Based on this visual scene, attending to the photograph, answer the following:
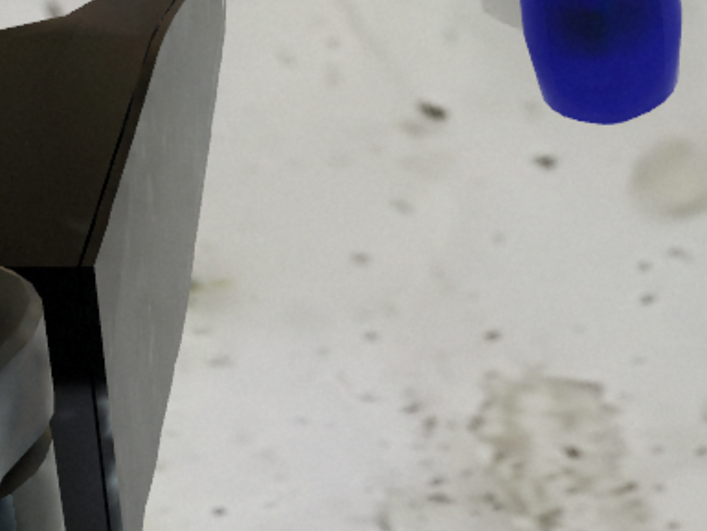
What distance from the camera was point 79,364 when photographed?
0.258 ft

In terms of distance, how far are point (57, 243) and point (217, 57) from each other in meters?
0.051

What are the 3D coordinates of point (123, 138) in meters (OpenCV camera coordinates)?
(-0.012, -0.007, 0.086)

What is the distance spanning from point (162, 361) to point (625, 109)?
0.185 meters

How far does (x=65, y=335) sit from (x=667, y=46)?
0.203 meters

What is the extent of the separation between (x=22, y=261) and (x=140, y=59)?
0.022 metres

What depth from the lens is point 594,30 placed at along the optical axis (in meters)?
0.260

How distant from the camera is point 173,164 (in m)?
0.102

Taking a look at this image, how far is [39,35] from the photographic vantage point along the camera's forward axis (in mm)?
98

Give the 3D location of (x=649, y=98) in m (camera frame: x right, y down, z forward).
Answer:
(0.050, -0.028, 0.271)

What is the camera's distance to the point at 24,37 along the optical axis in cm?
9.7

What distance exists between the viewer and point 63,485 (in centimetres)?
8.3

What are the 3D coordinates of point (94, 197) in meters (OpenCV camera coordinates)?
(-0.013, -0.003, 0.081)

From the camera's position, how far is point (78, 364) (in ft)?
0.258

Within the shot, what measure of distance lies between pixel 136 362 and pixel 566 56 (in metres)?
0.187

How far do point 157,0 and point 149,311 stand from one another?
0.025 metres

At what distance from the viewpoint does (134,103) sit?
0.090 meters

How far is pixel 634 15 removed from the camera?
259 mm
